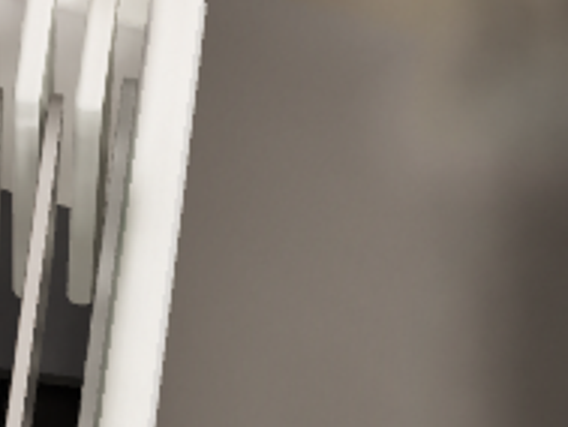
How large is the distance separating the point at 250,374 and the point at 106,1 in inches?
9.84

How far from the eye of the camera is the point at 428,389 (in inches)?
59.57

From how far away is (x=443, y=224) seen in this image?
1.54 metres

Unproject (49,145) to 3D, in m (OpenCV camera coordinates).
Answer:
(-0.085, -0.025, 1.307)

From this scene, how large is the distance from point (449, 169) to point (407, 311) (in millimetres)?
67

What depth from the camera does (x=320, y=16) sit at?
5.147 feet

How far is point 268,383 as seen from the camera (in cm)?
150.9

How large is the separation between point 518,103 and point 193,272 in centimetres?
16.0

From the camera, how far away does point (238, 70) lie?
61.32 inches

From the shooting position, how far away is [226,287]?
59.95 inches

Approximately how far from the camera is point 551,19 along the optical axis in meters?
1.58

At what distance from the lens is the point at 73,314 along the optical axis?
1498mm

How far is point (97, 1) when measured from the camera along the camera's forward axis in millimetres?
1312

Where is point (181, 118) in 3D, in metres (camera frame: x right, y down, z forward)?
(-0.036, -0.034, 1.282)

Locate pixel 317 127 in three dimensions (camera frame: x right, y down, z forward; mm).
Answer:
(14, -37, 1551)
